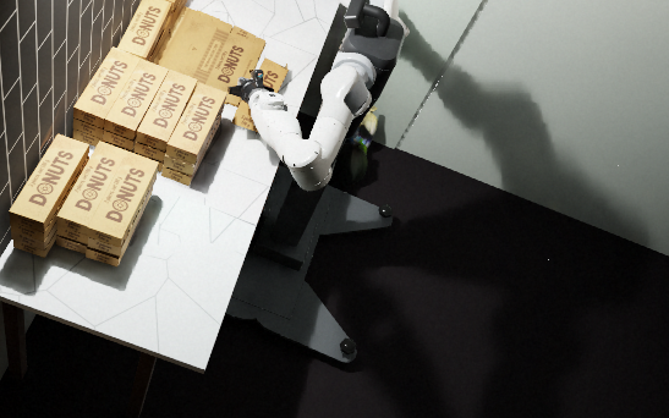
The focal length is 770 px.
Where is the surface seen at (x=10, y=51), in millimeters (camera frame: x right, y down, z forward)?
(-686, -333, 1638)

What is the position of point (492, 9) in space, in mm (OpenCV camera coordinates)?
(627, -795, 3074)

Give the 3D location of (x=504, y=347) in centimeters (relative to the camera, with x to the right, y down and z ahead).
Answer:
(73.9, 60.4, 336.8)

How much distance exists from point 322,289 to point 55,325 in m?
1.06

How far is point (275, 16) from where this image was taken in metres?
2.96

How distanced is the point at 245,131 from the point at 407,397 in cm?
127.8

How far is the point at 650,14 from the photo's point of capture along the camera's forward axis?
2923 mm

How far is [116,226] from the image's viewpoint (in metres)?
2.10

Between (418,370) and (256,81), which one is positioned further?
(418,370)

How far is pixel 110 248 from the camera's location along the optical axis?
2.14 m

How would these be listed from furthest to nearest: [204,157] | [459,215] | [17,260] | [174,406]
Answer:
[459,215] > [174,406] > [204,157] > [17,260]

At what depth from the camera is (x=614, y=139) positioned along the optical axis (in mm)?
3449

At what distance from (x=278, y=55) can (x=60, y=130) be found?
0.92 metres

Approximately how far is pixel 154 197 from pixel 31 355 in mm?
860

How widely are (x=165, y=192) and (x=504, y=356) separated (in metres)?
1.72

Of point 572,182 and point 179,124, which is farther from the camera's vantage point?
point 572,182

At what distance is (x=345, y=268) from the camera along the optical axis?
10.983 ft

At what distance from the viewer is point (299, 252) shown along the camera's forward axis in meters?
3.15

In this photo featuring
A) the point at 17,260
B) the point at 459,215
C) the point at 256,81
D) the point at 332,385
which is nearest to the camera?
the point at 17,260

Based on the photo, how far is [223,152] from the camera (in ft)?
8.32

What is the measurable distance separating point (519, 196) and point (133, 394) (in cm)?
218.2

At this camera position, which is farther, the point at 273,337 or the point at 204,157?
the point at 273,337

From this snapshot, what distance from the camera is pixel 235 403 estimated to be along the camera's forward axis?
9.448ft
